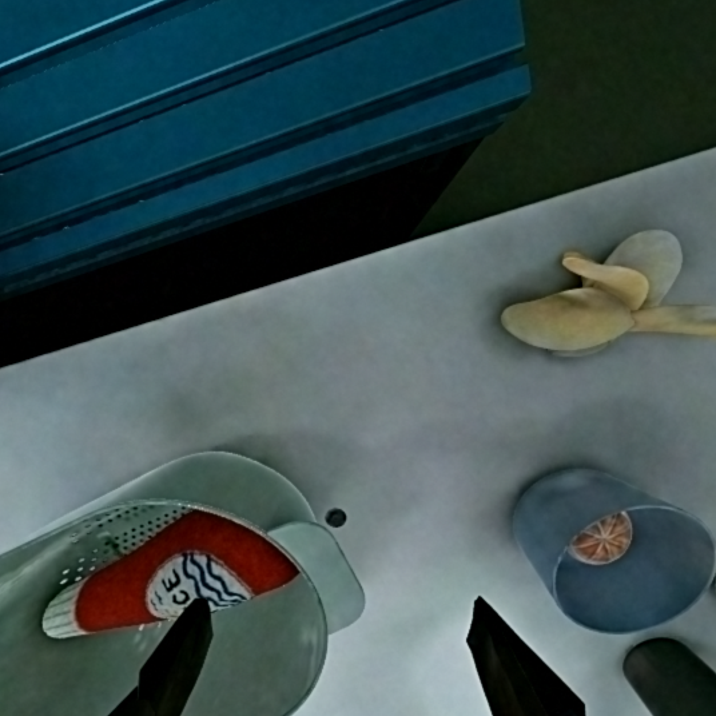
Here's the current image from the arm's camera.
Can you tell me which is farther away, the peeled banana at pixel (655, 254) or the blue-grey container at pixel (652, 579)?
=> the blue-grey container
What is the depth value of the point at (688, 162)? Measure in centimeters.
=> 21.2 centimeters
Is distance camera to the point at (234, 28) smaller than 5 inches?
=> no
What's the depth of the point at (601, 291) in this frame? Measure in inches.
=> 7.4 inches
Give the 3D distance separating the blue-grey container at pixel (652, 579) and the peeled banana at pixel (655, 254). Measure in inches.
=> 9.7 inches
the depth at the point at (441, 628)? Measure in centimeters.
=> 26.2 centimeters
